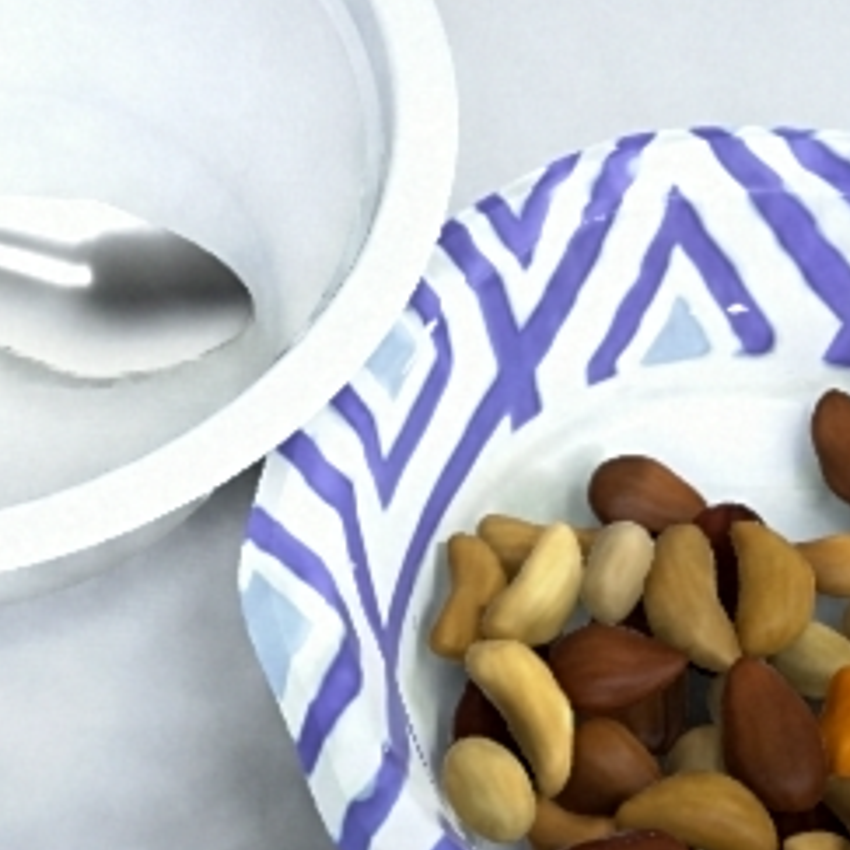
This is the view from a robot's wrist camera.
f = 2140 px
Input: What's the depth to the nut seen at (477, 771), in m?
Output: 0.293 metres
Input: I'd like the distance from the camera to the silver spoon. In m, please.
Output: 0.348 metres
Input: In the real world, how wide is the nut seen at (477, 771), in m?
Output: 0.012 metres
